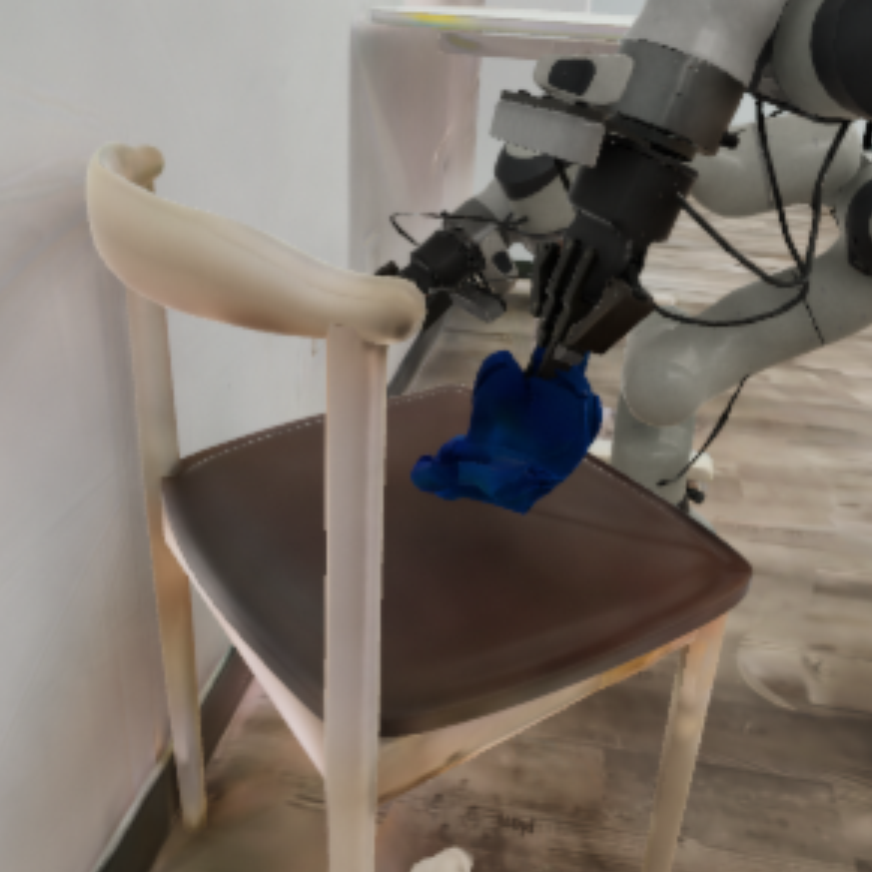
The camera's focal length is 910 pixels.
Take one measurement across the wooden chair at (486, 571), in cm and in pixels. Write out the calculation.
Actual span: about 48.9 cm
Opposite edges: (159, 623), (715, 536)
Span in pixels = sqrt((715 - 159)^2 + (623 - 536)^2) = 563 px
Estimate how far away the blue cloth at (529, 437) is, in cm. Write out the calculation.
Actual span: about 8.9 cm
Opposite edges: (470, 398), (575, 467)
Span in pixels = sqrt((575 - 470)^2 + (467 - 398)^2) = 126 px
Depth = focal length * actual span / span in pixels = 910 * 8.9 / 126 = 64.3 cm
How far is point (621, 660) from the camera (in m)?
0.59
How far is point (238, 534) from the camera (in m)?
0.67
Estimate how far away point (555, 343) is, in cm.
62.3
